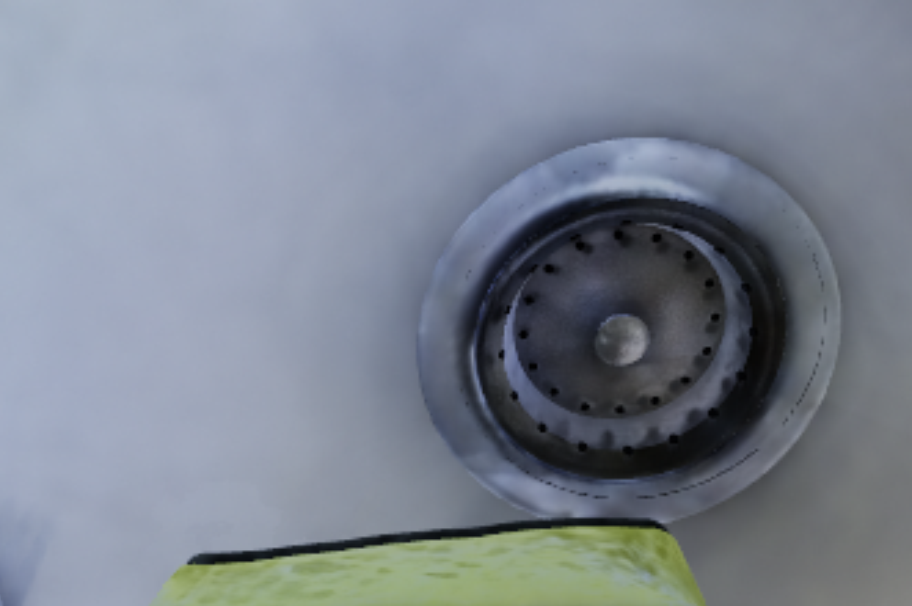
> Is the width of the sink drain strainer above 19 cm?
no
